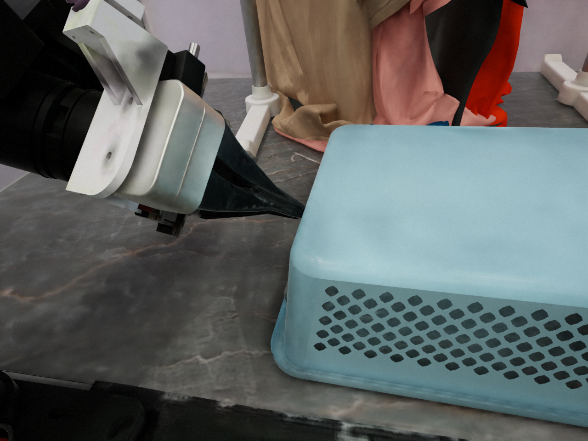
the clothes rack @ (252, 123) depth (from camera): 0.522 meters.
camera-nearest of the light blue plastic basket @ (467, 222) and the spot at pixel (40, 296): The light blue plastic basket @ (467, 222).
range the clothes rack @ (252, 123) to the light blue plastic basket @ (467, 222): 0.383 meters.
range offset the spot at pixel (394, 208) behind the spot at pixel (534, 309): 0.049 meters.
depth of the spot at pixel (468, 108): 0.469 meters.
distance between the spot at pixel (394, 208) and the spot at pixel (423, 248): 0.037 meters.
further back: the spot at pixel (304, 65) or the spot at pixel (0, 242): The spot at pixel (304, 65).
